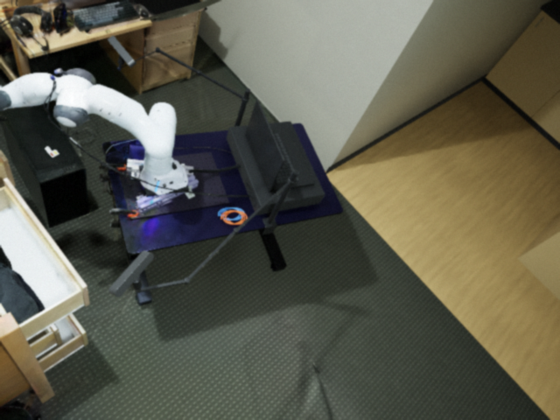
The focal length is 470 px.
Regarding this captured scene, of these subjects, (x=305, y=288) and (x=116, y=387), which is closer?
(x=116, y=387)

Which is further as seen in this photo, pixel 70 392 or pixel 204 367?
pixel 204 367

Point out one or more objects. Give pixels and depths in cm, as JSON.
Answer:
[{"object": "keyboard", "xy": [116, 17], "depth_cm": 260.9}, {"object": "headset", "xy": [21, 26], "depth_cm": 230.5}, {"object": "laptop", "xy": [263, 142], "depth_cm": 217.7}]

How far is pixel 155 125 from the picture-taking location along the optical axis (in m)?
1.755

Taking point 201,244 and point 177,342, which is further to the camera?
point 201,244

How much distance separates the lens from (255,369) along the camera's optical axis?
2.604 m

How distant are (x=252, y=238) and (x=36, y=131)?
138.3 cm

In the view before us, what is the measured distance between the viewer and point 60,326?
2.383 metres

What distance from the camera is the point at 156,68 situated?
10.855 ft

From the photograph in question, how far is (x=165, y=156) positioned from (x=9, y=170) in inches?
32.74

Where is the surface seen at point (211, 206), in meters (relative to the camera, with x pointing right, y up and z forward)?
(-0.321, 0.018, 2.189)

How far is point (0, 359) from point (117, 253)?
1.170 meters

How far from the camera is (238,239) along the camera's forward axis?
301.2 centimetres

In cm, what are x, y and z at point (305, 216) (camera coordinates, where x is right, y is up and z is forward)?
(12.8, -3.3, 232.8)

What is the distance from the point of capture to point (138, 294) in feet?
8.408

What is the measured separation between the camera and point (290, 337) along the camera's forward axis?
9.059 ft

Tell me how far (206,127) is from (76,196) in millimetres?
1153

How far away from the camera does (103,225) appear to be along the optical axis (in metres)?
2.797
